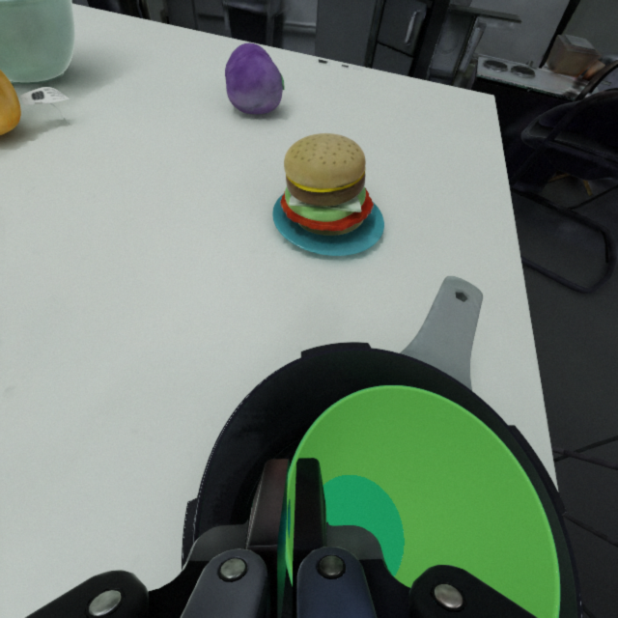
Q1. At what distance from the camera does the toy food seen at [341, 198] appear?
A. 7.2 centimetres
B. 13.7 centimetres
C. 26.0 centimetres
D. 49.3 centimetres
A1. C. 26.0 centimetres

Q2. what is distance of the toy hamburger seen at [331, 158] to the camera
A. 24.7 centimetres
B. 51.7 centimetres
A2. A. 24.7 centimetres

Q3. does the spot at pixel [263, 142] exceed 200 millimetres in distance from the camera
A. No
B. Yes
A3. B. Yes

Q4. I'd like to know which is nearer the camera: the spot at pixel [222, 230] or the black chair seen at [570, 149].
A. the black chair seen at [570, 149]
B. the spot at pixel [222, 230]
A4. B. the spot at pixel [222, 230]

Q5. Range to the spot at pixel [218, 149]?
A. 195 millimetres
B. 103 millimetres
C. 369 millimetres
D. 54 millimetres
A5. C. 369 millimetres

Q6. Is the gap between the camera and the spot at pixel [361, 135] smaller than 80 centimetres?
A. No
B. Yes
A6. B. Yes

